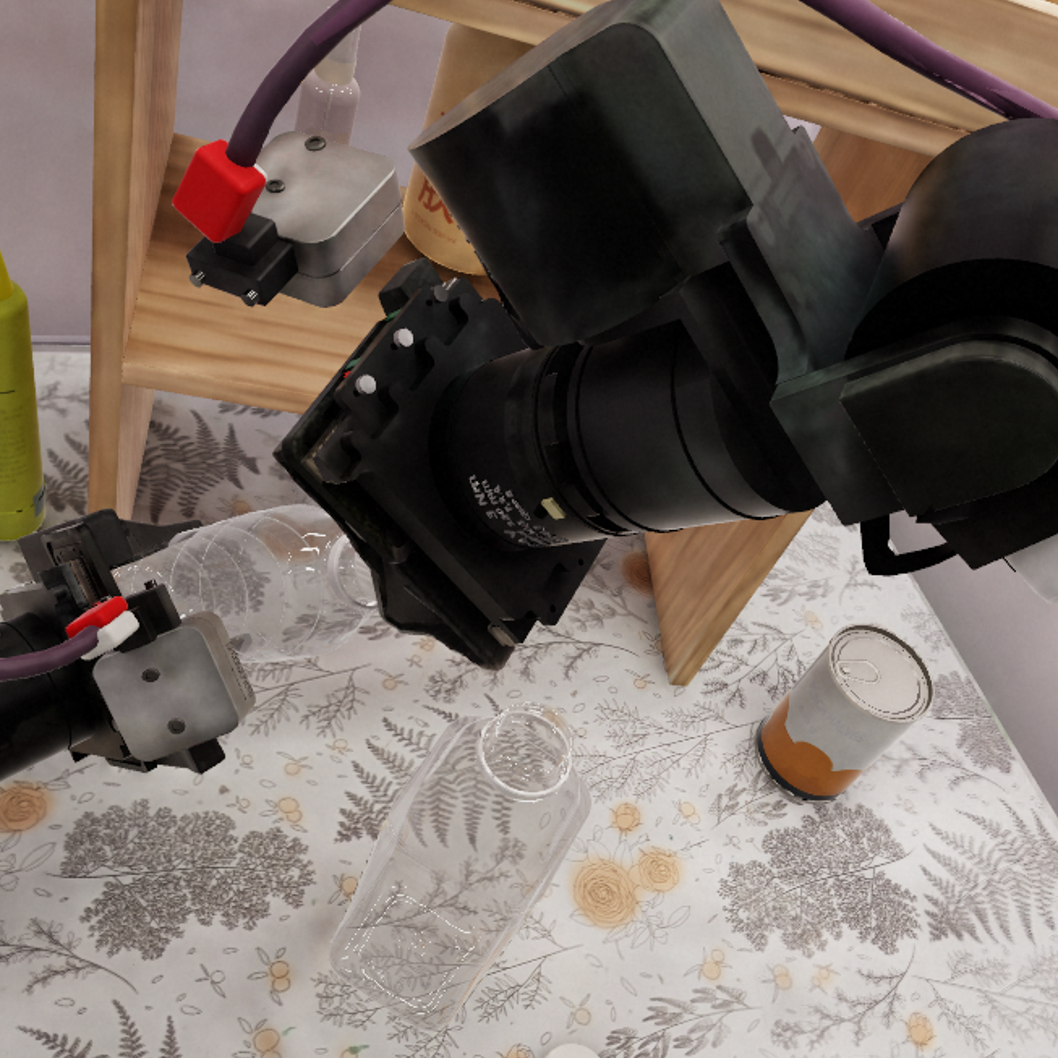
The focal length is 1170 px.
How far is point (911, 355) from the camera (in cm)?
22.1
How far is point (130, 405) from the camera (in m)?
0.637
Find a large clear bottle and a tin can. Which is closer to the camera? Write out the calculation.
Large clear bottle: pixel (507, 812), depth ≈ 48.0 cm
Tin can: pixel (825, 713), depth ≈ 74.2 cm
Compare the depths: 48.0 < 74.2
Answer: large clear bottle
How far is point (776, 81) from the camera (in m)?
0.473
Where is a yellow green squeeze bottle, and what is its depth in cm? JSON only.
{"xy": [4, 407], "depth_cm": 64.3}
